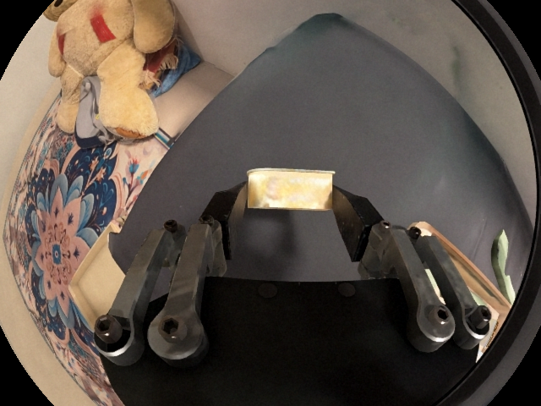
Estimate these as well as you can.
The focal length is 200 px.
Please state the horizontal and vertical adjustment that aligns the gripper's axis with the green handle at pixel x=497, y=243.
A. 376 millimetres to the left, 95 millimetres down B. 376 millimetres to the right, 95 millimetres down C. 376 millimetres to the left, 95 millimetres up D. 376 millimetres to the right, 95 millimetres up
B
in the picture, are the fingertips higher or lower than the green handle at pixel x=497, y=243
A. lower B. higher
B
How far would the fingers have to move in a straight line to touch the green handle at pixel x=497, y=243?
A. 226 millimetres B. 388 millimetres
B
